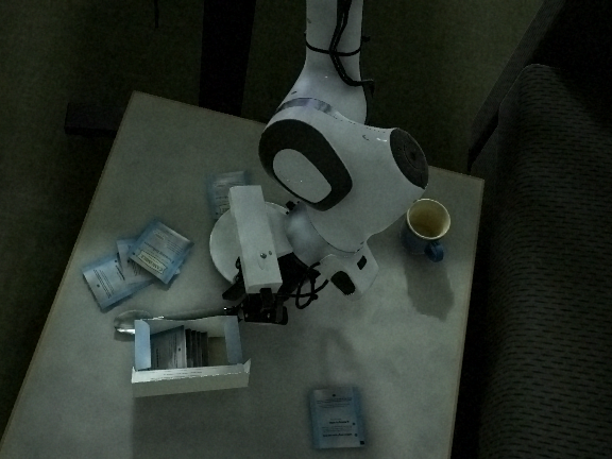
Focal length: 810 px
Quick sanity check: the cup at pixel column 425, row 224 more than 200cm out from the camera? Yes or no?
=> no
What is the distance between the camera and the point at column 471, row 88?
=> 192.6cm
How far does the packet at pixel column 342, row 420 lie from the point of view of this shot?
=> 105.1cm
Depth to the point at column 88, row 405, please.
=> 101.5cm
